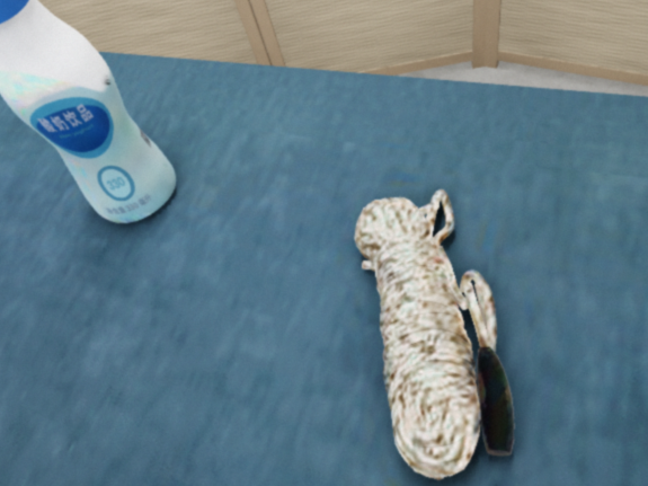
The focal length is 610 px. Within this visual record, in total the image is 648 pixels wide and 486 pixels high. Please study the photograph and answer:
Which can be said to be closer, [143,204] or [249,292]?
[249,292]

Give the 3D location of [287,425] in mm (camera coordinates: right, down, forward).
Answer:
(-21, 106, 356)

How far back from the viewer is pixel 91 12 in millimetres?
1300

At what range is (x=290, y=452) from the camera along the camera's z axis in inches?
13.70

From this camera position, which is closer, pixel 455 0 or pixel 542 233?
pixel 542 233

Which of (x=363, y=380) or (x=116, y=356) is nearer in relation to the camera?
(x=363, y=380)

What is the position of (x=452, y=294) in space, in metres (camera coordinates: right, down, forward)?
(0.073, 0.030, 0.350)

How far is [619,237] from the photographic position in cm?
37.8

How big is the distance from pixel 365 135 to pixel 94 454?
28.4cm

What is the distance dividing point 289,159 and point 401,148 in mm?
84

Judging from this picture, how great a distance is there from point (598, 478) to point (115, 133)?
346 mm

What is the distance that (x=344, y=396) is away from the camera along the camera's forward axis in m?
0.359

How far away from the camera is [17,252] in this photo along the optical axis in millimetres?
466

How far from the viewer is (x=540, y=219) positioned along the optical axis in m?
0.395

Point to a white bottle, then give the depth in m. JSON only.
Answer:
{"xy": [98, 139], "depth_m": 0.392}

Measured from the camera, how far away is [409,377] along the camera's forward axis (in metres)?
0.318

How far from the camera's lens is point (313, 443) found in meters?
0.348

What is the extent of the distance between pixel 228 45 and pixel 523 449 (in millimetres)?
1241
